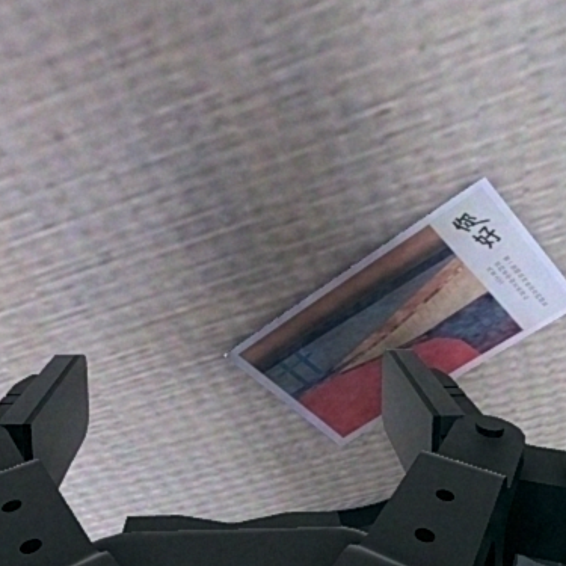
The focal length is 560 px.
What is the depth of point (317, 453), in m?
0.304
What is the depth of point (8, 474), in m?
0.080
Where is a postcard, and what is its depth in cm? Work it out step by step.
Location: (325, 353)
Endpoints: (287, 404), (534, 239)
Size in the image = sqrt((534 - 287)**2 + (404 - 239)**2) = 297 px
Real size ~ 13.9 cm
Distance from the camera = focal length * real size / size in the image = 560 * 13.9 / 297 = 26.2 cm
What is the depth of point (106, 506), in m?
0.320
